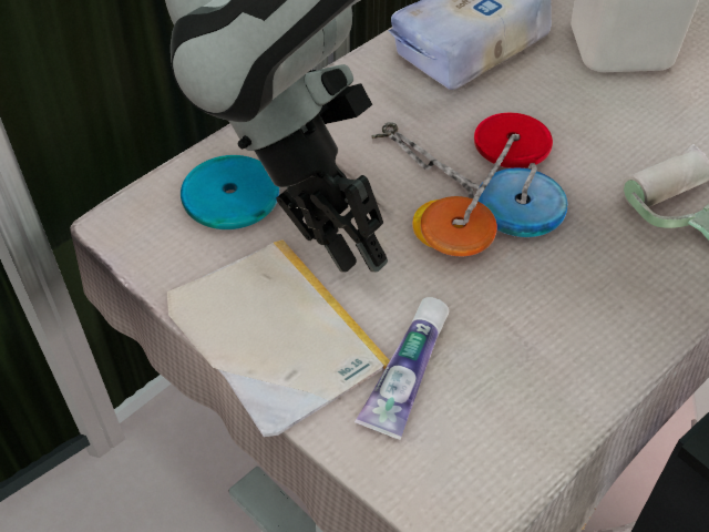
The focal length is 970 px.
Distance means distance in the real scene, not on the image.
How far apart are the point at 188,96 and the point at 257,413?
33.1 centimetres

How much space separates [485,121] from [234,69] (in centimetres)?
53.8

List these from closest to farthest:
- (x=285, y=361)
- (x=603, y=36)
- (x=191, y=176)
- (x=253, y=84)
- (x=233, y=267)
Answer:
(x=253, y=84) → (x=285, y=361) → (x=233, y=267) → (x=191, y=176) → (x=603, y=36)

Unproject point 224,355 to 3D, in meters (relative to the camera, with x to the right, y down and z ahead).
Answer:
(-0.136, 0.093, 1.011)

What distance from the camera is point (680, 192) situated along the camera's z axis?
3.781 ft

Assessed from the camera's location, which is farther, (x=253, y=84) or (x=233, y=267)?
(x=233, y=267)

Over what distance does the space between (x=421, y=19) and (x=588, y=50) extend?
23.1cm

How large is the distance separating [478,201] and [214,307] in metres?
0.338

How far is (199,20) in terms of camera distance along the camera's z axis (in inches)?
30.39

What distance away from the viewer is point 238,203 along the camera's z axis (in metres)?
1.144

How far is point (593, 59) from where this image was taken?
4.272ft

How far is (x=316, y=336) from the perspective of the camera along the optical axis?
102.7cm

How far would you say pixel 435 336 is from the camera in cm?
101.1

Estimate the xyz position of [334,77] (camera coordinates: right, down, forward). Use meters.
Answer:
(-0.020, -0.189, 0.965)

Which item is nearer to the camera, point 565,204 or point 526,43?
point 565,204

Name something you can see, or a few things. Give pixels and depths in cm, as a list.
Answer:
- teal disc (213, 213): 113.3 cm
- purple toothpaste tube (407, 368): 98.1 cm
- lint roller (685, 169): 114.2 cm
- cream book (265, 295): 106.2 cm

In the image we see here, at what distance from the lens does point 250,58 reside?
760 millimetres

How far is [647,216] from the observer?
1.122 m
